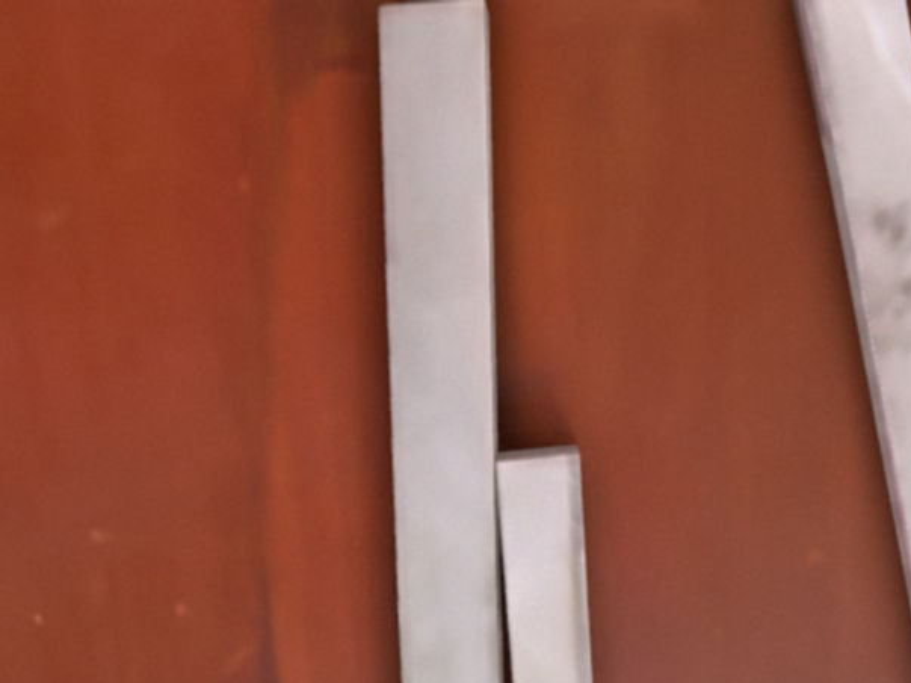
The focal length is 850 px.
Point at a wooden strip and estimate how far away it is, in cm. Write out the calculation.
Pixel: (429, 295)
Edge pixels: (393, 437), (496, 434)
Apparent span = √((496 - 393)² + (437 - 434)²) = 103 px
True span ≈ 1.7 cm
Distance from the camera = focal length × true span / apparent span = 850 × 1.7 / 103 = 14.0 cm
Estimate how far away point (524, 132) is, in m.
0.137
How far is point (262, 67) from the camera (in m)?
0.134
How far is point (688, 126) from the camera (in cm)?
13.7
